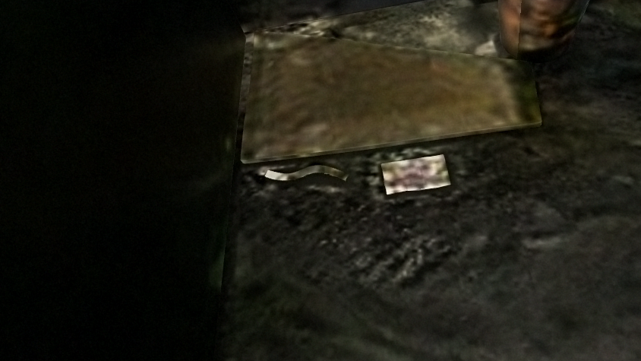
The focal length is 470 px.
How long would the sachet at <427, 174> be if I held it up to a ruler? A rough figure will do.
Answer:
6 cm.
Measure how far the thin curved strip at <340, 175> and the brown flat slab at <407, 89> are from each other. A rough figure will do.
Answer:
11 cm.
